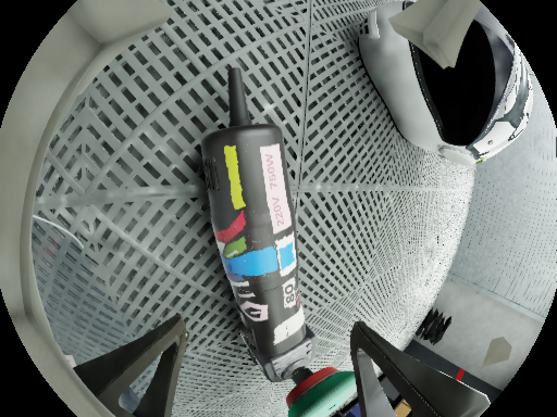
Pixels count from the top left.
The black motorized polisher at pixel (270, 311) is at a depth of 146 mm.
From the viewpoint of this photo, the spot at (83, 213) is 105 mm away.
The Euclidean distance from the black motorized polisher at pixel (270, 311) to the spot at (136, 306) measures 134 mm.
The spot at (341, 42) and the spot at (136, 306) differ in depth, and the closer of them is the spot at (136, 306).
